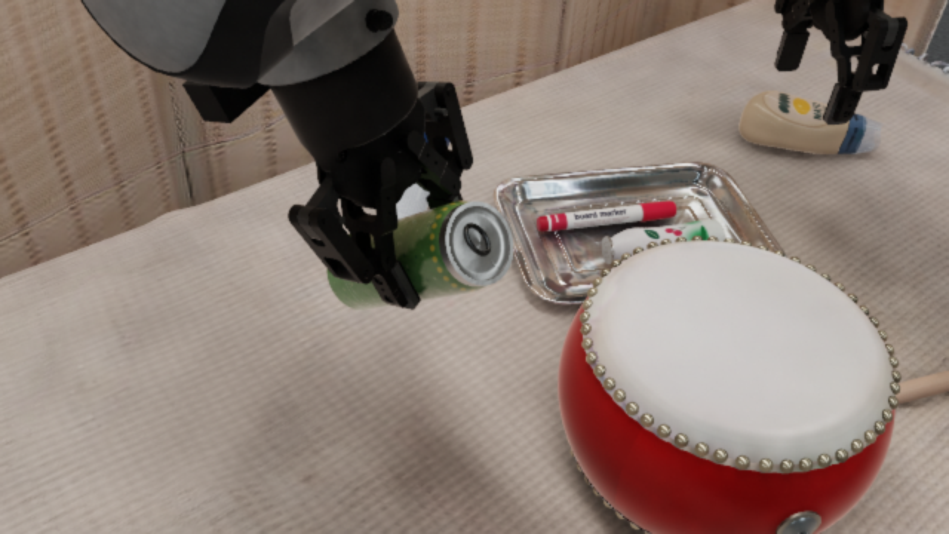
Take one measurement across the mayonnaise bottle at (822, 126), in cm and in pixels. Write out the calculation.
True size ≈ 15.4 cm
Endpoints: (741, 113), (880, 136)
Apparent size = √((880 − 741)² + (136 − 113)²) = 141 px
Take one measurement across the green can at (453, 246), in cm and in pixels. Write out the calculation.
True size ≈ 5.4 cm
Endpoints: (442, 206), (468, 293)
Apparent size = √((468 − 442)² + (293 − 206)²) = 91 px
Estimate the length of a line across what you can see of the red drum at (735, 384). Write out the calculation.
True size ≈ 22.9 cm
Endpoints: (557, 384), (898, 384)
Apparent size = 898 − 557 = 341 px
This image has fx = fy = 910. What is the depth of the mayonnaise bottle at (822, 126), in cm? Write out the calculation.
Distance = focal length × true size / apparent size = 910 × 15.4 / 141 = 99.4 cm
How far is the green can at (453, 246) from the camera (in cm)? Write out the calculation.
Distance = focal length × true size / apparent size = 910 × 5.4 / 91 = 54.0 cm
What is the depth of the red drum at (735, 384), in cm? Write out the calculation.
Distance = focal length × true size / apparent size = 910 × 22.9 / 341 = 61.1 cm
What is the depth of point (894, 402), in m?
0.605
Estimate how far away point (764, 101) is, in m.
1.019
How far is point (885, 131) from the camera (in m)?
1.088
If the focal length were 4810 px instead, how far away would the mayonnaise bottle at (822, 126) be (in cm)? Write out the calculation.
Distance = focal length × true size / apparent size = 4810 × 15.4 / 141 = 525.3 cm
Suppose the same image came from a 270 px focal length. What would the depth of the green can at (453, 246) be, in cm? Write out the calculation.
Distance = focal length × true size / apparent size = 270 × 5.4 / 91 = 16.0 cm
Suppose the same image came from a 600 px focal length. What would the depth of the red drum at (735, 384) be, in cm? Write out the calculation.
Distance = focal length × true size / apparent size = 600 × 22.9 / 341 = 40.3 cm
